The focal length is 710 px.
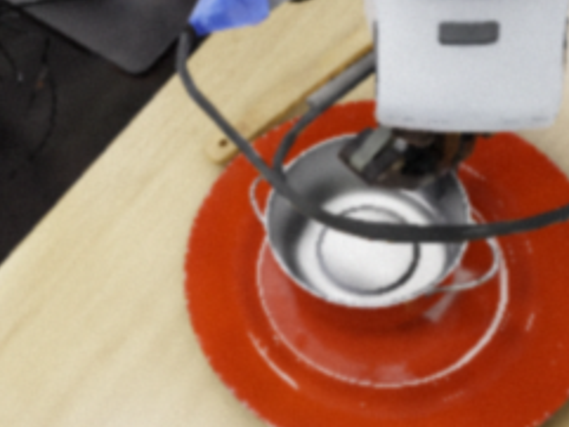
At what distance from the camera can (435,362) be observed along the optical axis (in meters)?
0.486

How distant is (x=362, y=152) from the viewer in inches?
16.25

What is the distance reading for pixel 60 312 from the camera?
21.26 inches

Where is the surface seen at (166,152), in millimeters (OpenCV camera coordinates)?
(-103, -52, 594)

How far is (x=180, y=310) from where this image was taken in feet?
1.732

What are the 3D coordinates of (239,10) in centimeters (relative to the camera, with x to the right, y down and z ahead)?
(-2.5, -10.2, 35.6)

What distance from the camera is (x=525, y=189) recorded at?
0.515 metres

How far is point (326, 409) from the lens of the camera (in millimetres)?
467

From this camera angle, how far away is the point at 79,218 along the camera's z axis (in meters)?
0.577

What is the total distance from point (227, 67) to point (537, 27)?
0.367 m

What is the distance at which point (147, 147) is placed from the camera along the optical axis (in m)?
0.600

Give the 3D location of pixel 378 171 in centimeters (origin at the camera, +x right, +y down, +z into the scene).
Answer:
(4.5, -2.4, 40.6)

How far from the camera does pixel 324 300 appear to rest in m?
0.463
